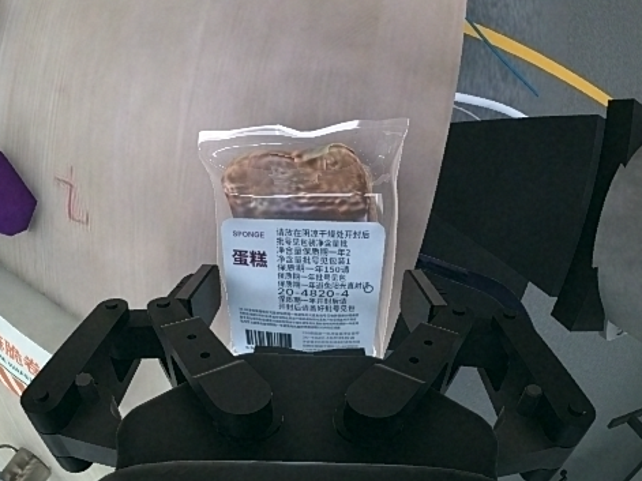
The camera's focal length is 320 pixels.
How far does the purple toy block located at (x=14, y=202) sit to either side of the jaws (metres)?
0.205 metres left.
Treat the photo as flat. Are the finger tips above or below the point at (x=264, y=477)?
Above.
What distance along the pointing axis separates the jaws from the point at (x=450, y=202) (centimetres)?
About 26.4 centimetres.
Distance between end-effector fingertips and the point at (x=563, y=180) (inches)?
About 8.3 inches.
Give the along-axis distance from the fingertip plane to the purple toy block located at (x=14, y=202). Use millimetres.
About 12 millimetres.
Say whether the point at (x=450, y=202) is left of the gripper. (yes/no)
No.
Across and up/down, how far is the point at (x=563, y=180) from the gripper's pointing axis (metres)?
0.196 metres right, 0.044 metres up.
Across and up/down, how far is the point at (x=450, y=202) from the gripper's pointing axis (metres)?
0.185 metres right, 0.014 metres down.
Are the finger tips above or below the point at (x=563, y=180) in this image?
Below.
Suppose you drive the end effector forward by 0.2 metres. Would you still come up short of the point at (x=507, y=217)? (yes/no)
No.
